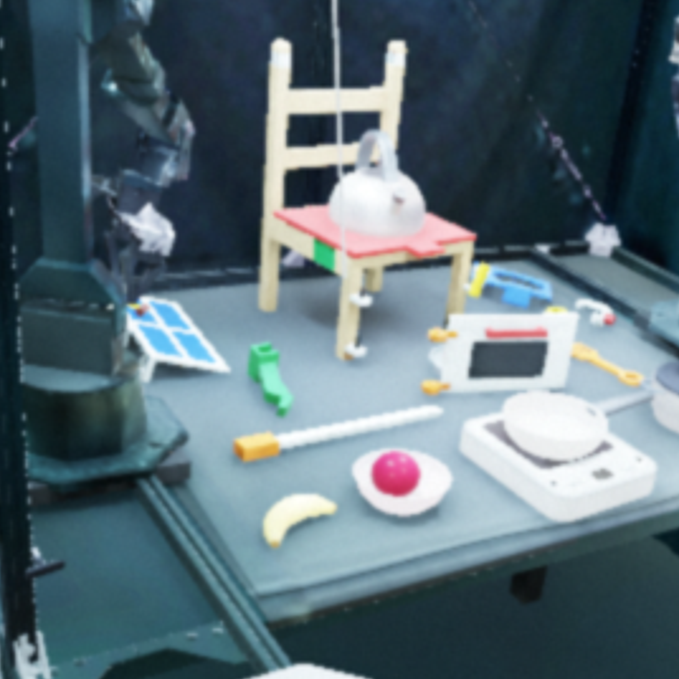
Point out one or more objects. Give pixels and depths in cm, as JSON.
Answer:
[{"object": "frying pan", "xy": [548, 424], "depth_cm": 121.6}, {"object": "small kettle", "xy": [371, 206], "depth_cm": 140.6}, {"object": "chair", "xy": [305, 239], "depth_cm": 143.3}, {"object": "door", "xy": [467, 338], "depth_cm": 132.2}, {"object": "white toy stove", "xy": [621, 482], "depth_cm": 110.9}, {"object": "long white bar", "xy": [249, 444], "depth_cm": 114.6}]

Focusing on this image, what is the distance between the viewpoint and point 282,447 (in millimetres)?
1171

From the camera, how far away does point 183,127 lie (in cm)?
130.3

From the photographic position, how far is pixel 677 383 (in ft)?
4.21

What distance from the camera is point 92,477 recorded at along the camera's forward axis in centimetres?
104.2

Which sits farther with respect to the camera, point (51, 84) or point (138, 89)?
point (138, 89)

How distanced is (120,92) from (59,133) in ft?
0.77

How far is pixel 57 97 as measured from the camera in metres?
1.00

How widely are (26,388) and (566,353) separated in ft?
2.19

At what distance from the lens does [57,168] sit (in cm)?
101.9

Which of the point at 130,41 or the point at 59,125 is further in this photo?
the point at 130,41

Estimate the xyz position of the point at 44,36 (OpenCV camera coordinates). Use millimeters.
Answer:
(-250, -257, 980)

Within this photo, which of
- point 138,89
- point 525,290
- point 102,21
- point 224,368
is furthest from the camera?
point 525,290

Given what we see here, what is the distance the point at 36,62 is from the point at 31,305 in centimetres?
22.8

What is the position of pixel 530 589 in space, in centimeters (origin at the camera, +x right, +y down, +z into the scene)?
(40.2, 52.3, 218.5)

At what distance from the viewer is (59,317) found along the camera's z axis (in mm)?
1064

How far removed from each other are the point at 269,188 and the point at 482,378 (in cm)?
39.0

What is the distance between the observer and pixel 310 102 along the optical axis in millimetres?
1470
